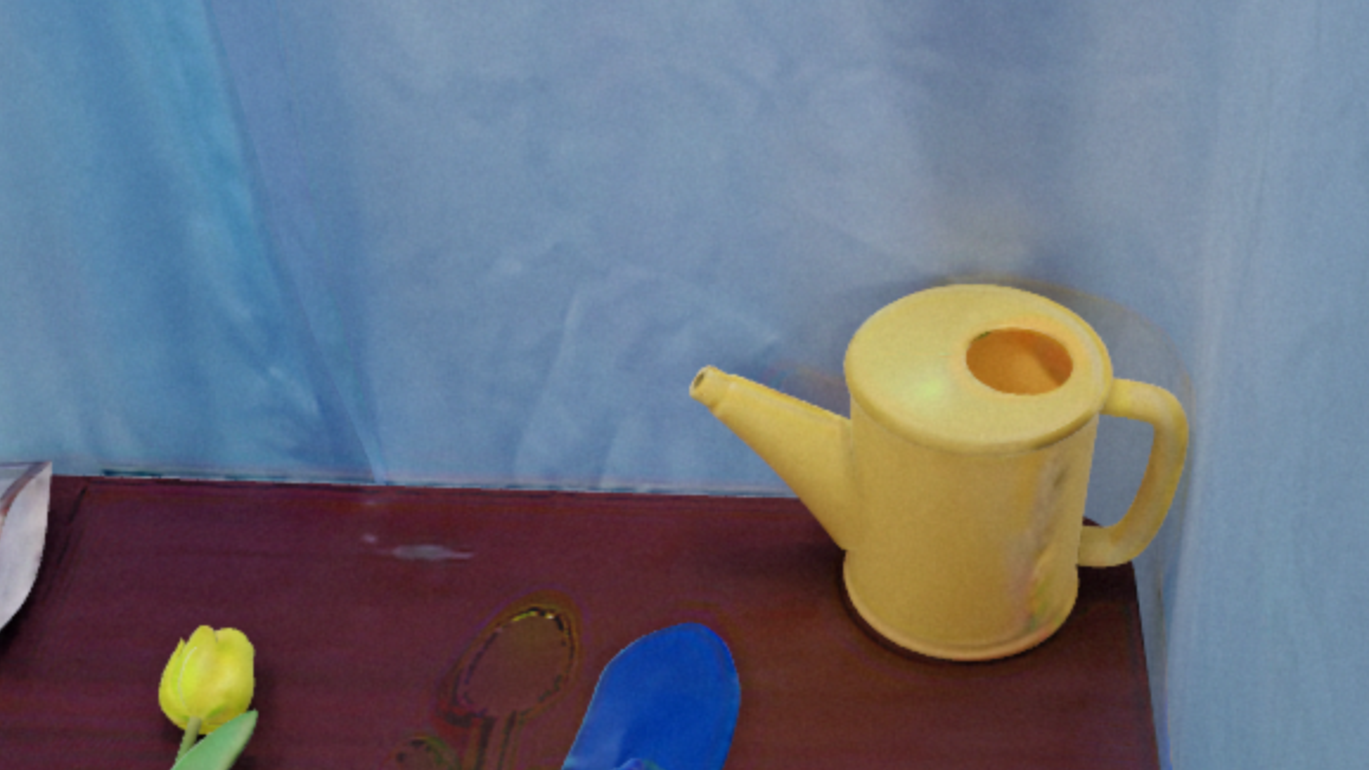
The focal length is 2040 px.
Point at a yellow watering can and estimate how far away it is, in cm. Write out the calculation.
Pixel: (936, 576)
Endpoints: (831, 537), (1096, 331)
Apparent size = √((1096 − 831)² + (537 − 331)²) = 336 px
Actual size ≈ 13.3 cm
Distance = focal length × actual size / apparent size = 2040 × 13.3 / 336 = 80.8 cm
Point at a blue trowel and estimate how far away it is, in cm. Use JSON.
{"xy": [673, 747], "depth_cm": 78.4}
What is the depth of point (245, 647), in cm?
80.1
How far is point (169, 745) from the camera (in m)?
0.792
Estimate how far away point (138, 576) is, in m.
0.863
